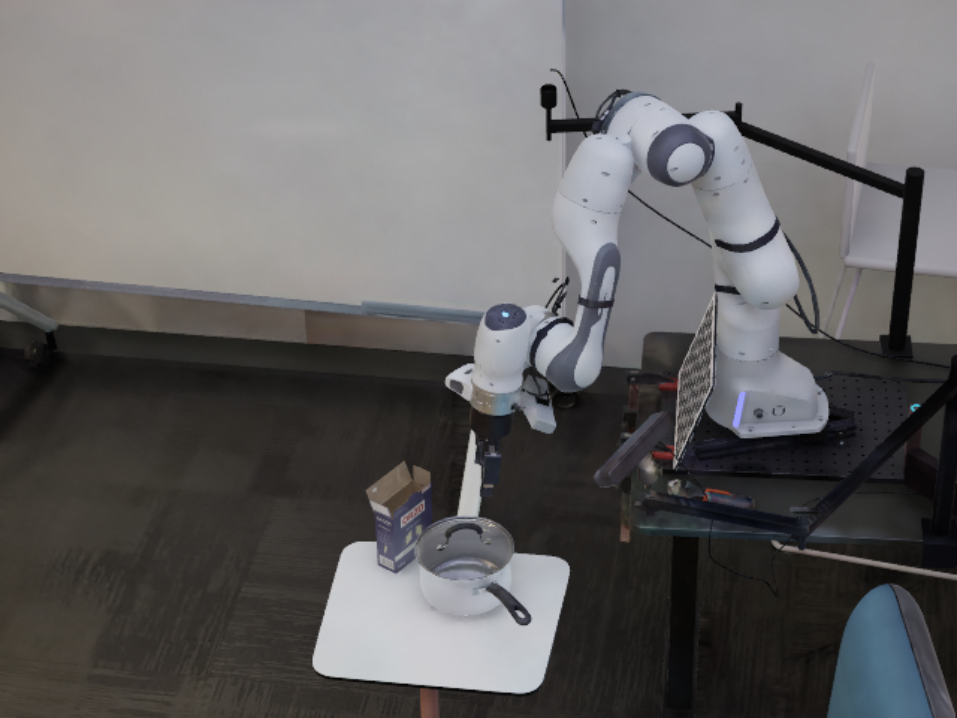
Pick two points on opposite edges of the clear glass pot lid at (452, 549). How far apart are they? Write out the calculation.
Actual size ~ 16.4 cm
Endpoints: (417, 549), (511, 549)
Size in the image = 511 - 417 = 94 px
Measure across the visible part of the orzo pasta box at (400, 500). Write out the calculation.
Actual size ~ 17.9 cm
Endpoints: (395, 466), (410, 562)
Size in the image = sqrt((410 - 395)**2 + (562 - 466)**2) = 97 px
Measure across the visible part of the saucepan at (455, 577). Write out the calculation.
Actual size ~ 16.0 cm
Endpoints: (421, 586), (509, 565)
Size in the image = sqrt((509 - 421)**2 + (586 - 565)**2) = 90 px
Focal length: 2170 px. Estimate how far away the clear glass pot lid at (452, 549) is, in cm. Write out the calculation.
Distance from the camera = focal length * actual size / size in the image = 2170 * 16.4 / 94 = 378.6 cm
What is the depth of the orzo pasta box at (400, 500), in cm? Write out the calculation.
Distance from the camera = focal length * actual size / size in the image = 2170 * 17.9 / 97 = 400.4 cm
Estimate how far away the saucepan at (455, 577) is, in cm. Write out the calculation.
Distance from the camera = focal length * actual size / size in the image = 2170 * 16.0 / 90 = 385.8 cm
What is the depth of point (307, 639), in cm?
469.2
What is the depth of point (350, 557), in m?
3.96
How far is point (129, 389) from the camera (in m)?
5.46
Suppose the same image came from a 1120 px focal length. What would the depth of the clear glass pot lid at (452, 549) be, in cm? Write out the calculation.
Distance from the camera = focal length * actual size / size in the image = 1120 * 16.4 / 94 = 195.4 cm
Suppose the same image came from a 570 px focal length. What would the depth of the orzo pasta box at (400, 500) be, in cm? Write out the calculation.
Distance from the camera = focal length * actual size / size in the image = 570 * 17.9 / 97 = 105.2 cm
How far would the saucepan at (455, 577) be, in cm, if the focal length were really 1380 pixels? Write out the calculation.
Distance from the camera = focal length * actual size / size in the image = 1380 * 16.0 / 90 = 245.3 cm
